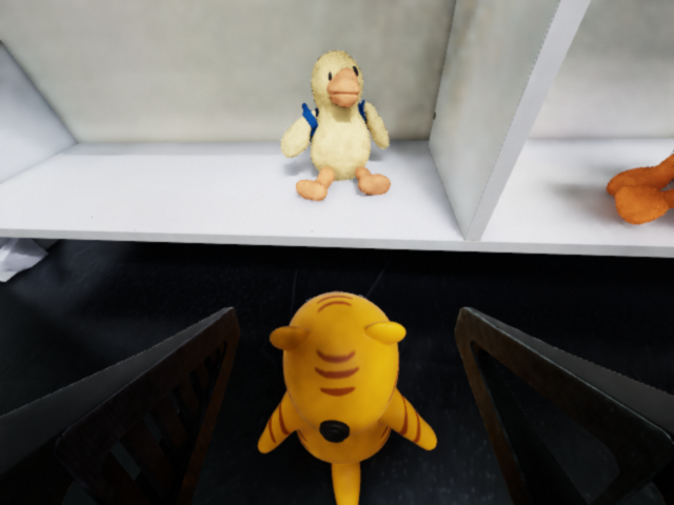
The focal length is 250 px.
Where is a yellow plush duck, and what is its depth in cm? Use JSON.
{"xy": [333, 89], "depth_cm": 21.1}
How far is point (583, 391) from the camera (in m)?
0.050
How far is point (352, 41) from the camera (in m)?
0.278
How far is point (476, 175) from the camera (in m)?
0.185
